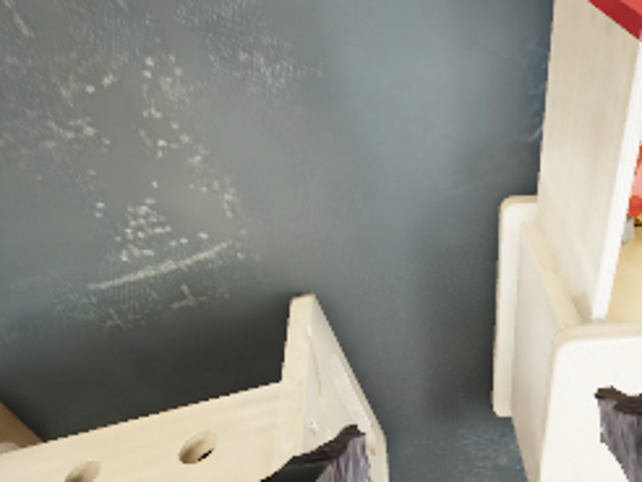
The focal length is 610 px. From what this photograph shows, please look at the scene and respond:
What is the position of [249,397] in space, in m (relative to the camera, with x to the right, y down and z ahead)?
(-0.030, 0.072, 0.281)

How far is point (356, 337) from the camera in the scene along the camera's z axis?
1.118 ft

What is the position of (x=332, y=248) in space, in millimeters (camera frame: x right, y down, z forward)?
(8, 5, 311)

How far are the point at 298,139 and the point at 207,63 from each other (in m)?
0.045

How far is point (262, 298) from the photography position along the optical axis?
1.084 ft

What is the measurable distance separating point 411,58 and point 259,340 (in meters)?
0.171

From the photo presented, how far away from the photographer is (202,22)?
0.262 meters

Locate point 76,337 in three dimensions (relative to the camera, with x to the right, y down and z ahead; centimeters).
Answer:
(-12.3, 5.4, 35.1)

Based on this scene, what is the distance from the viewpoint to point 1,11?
268mm

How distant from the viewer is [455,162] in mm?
282

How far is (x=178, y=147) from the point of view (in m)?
0.290

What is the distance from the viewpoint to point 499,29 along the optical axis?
0.822 feet

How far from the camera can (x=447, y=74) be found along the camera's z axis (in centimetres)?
26.2

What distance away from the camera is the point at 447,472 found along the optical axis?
40.1 cm
